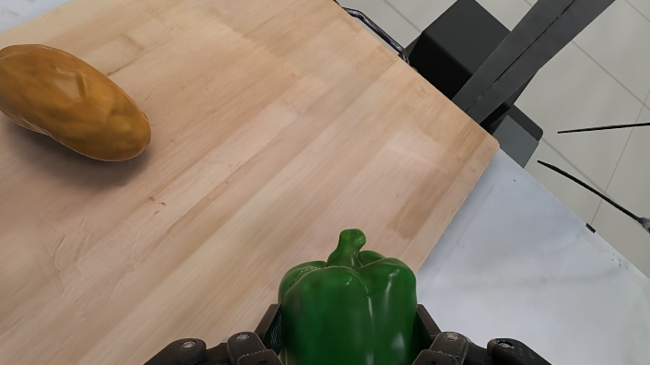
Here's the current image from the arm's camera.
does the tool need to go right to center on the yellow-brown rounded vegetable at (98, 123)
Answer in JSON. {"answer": false}
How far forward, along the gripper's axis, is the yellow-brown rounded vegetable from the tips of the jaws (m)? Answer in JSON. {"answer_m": 0.021}
